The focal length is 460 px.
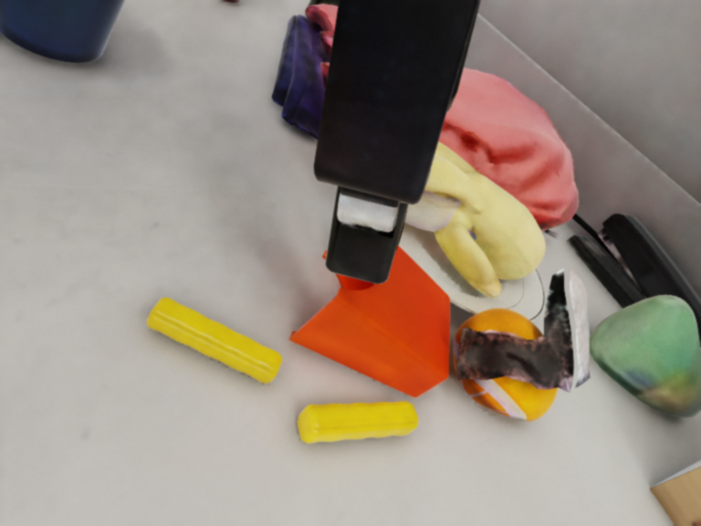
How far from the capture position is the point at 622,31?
50.0cm

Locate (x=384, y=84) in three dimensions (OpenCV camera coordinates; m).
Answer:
(0.007, -0.038, 0.098)

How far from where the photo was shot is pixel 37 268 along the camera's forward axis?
171 mm

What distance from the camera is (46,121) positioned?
0.223m

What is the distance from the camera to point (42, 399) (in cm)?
14.3

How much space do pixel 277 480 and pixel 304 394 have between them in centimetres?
3.8

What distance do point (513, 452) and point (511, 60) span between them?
50.7cm

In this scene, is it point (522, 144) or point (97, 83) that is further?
point (522, 144)

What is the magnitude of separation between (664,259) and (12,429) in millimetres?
487

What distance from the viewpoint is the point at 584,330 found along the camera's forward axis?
22.3 cm

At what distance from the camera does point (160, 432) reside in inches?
6.05

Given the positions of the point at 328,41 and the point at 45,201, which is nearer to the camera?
the point at 45,201

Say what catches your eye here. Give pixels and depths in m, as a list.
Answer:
- green toy (653,367): 0.313 m
- yellow plush banana (460,197): 0.278 m
- yellow toy fry (215,342): 0.176 m
- orange toy food (507,343): 0.223 m

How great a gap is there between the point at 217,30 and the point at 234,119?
0.139 meters

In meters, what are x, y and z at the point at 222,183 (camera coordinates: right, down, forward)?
(-0.072, -0.045, 0.260)

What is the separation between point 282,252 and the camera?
246 millimetres

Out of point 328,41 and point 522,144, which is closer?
point 522,144

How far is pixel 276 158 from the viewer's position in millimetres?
307
